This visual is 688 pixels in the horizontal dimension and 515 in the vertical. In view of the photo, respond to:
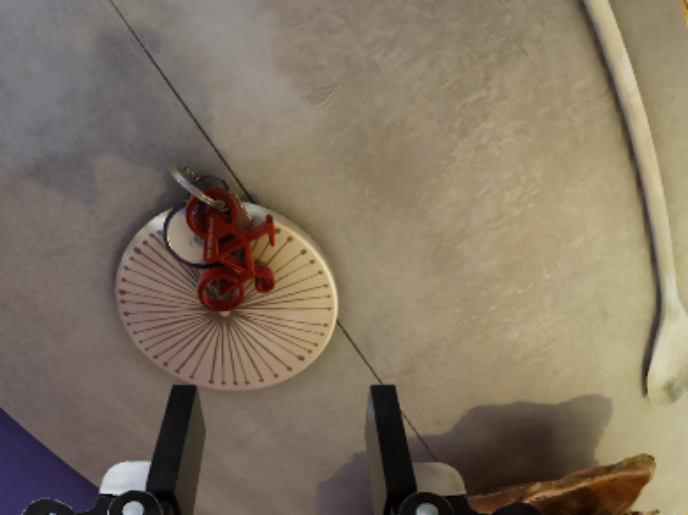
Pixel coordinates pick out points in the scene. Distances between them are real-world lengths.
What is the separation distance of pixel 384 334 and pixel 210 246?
101 millimetres

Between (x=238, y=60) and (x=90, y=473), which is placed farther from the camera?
(x=90, y=473)

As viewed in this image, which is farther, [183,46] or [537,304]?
[537,304]

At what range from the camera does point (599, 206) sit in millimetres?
215

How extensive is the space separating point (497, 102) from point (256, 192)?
107 mm

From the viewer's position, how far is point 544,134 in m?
0.20

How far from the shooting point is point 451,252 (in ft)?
0.72

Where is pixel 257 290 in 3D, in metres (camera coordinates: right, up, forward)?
(-0.036, -0.014, 0.200)

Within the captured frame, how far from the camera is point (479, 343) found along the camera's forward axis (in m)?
0.25

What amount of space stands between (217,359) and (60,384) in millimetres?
104

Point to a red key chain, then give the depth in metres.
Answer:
(204, 225), 0.184 metres

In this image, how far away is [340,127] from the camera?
18.6 cm

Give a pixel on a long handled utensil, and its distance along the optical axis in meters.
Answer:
[678,364], 0.277 meters

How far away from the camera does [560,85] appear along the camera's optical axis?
7.25 inches

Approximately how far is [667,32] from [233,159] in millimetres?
208

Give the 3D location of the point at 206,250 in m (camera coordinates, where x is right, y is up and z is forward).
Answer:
(-0.054, 0.003, 0.184)

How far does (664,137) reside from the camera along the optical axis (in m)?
0.20

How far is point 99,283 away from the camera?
0.21 m

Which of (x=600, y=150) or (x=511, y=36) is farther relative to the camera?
(x=600, y=150)
